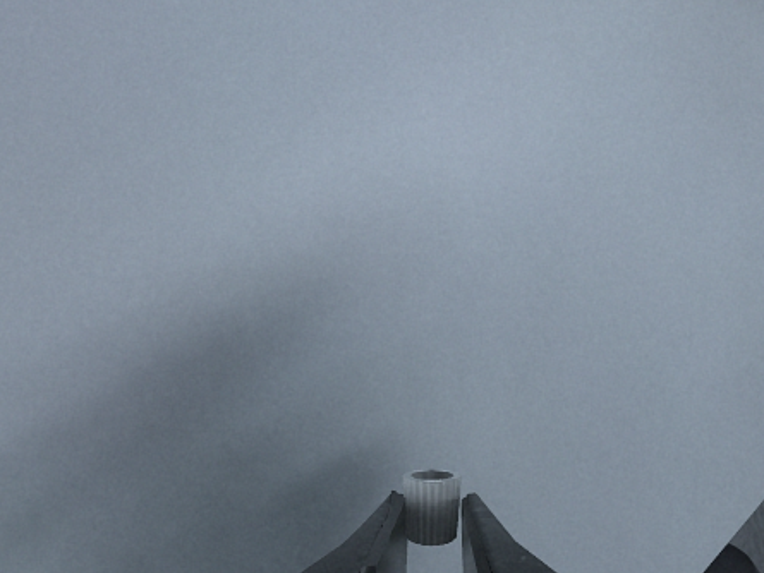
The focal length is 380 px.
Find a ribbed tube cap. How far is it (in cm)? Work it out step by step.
Pixel: (435, 500)
Endpoints: (432, 470), (432, 545)
Span in pixels = 545 - 470 = 75 px
Physical span ≈ 2.0 cm
Depth = focal length × physical span / span in pixels = 380 × 2.0 / 75 = 10.1 cm
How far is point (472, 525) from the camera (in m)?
0.081
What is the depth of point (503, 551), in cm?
6.8
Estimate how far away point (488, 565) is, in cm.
6.3
